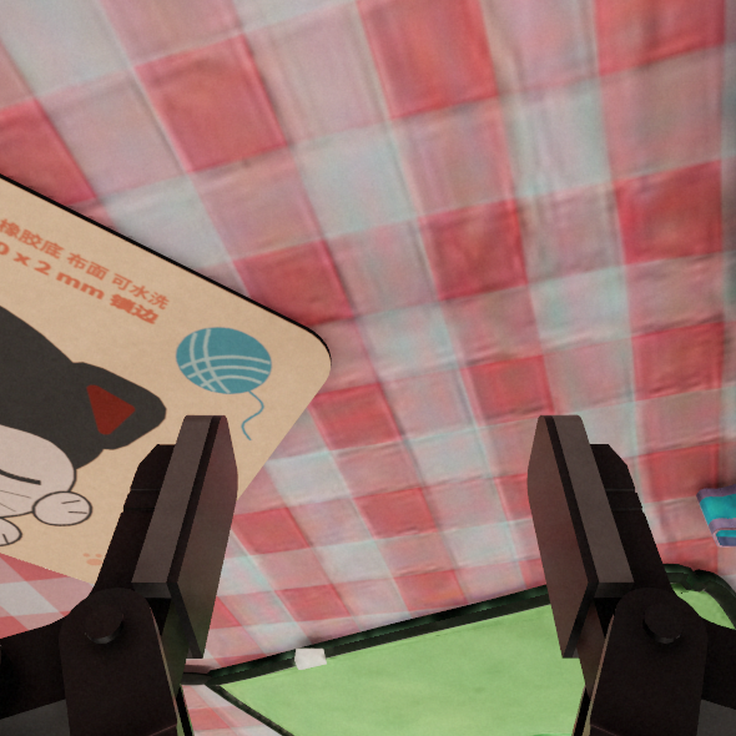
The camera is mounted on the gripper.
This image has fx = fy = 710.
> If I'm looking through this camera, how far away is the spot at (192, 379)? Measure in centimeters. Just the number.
26.0
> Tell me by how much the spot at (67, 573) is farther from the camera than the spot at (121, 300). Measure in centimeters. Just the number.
11.1
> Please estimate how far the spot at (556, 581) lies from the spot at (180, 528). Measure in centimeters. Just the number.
6.2
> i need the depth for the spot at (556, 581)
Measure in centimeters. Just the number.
11.7
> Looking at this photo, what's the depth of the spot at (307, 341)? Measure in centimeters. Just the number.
24.5
